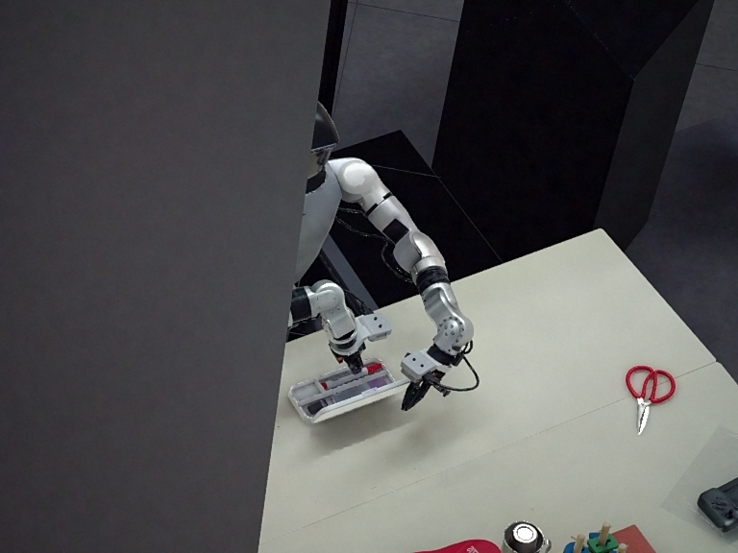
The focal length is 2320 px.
Operator: What's the camera depth reading for the spot at 86,406? Give it in feet. Format: JSON
Robot: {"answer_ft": 9.4}
Operator: Give me the depth of the red scissors near 640,409. Give it in feet. Format: JSON
Robot: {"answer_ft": 14.9}
Operator: How far is the spot at 199,515 from where the picture was taken? Give it in feet. Format: JSON
Robot: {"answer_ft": 10.5}
Operator: Distance from camera: which is greater, the spot at 612,307 or the spot at 88,273? Format: JSON
Robot: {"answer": "spot at 612,307"}
Operator: The spot at 372,189: how much farther than the spot at 112,167? Give it in feet. Format: JSON
Robot: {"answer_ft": 6.1}
